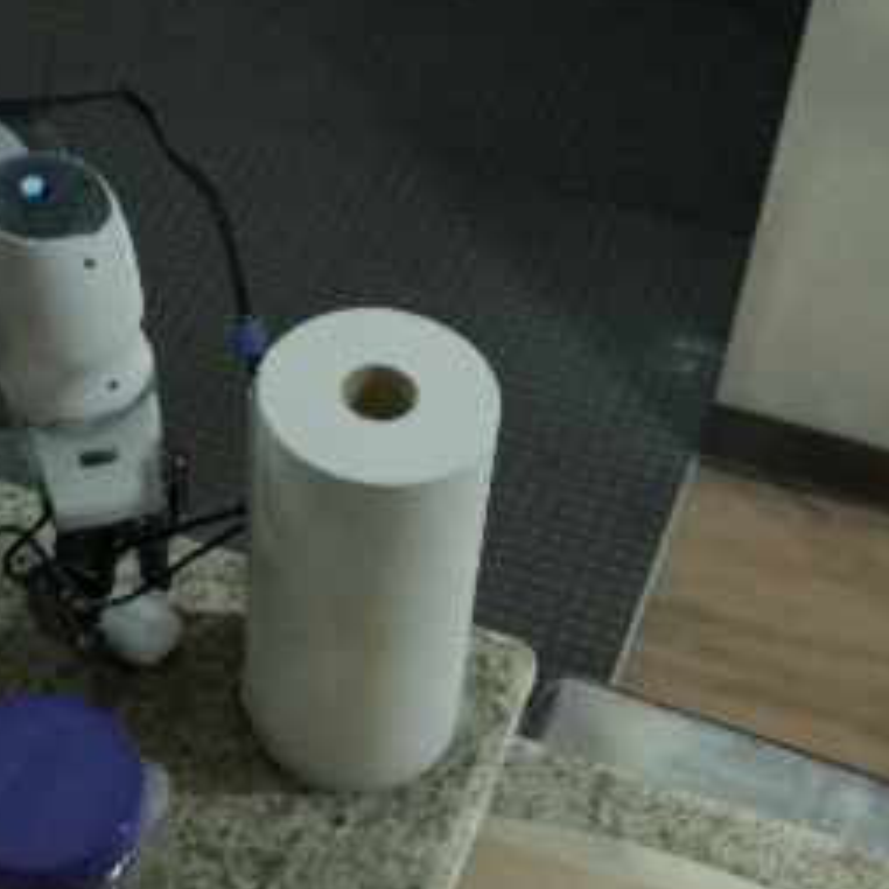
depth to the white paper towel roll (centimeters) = 117.6
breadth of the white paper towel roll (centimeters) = 13.7
